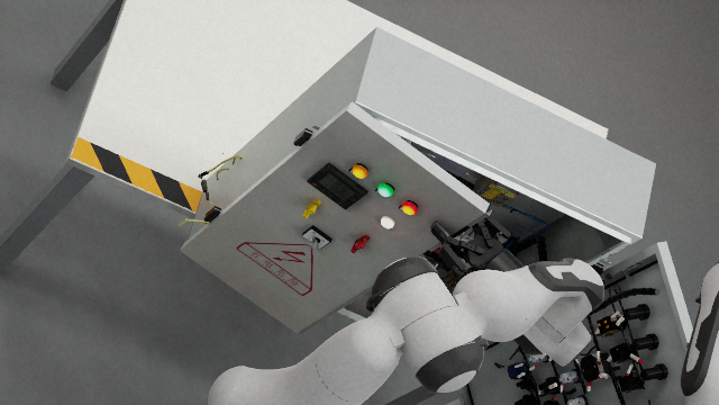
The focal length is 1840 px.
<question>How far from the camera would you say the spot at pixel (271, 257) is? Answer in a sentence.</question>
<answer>It's roughly 3.66 m from the lens.</answer>
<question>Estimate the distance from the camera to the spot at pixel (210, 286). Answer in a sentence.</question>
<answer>Its depth is about 4.77 m.</answer>
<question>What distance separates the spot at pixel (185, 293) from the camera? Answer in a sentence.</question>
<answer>It's 4.73 m away.</answer>
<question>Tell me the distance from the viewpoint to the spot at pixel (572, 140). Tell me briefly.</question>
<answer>Roughly 3.33 m.</answer>
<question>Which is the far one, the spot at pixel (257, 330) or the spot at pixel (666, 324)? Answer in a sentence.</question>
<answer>The farther one is the spot at pixel (257, 330).</answer>
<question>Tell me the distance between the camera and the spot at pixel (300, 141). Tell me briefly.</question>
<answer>Roughly 3.29 m from the viewpoint.</answer>
